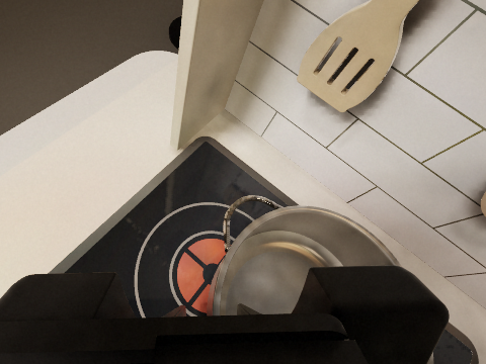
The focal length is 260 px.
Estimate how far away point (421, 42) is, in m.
0.132
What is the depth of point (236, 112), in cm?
24.9
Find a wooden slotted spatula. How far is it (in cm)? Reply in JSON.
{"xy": [361, 25], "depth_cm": 12.4}
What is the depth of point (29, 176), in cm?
19.5
